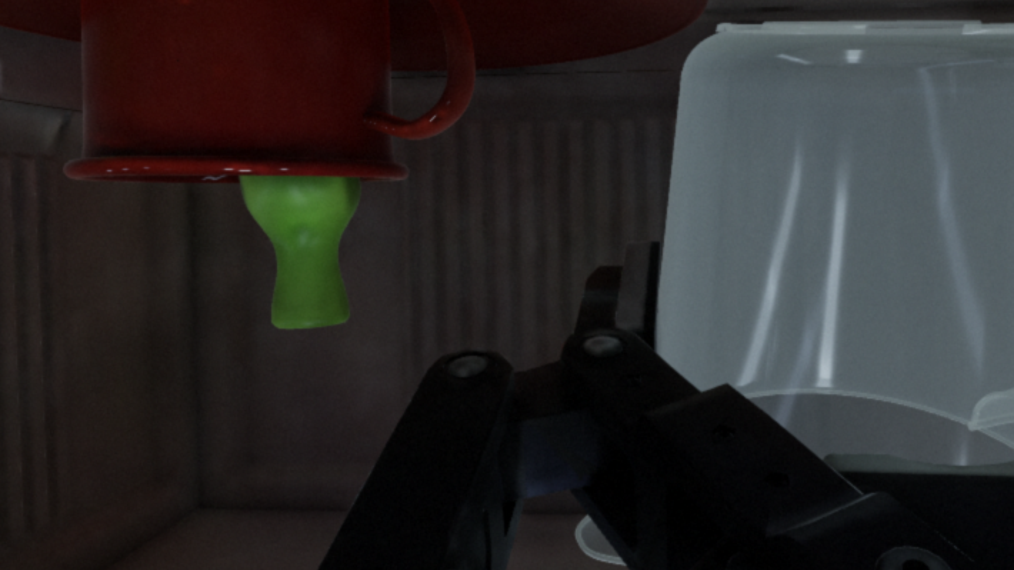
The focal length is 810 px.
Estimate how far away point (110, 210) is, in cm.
38.0
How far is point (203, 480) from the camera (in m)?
0.43
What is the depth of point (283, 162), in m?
0.20
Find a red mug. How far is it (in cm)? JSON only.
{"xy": [222, 76], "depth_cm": 20.2}
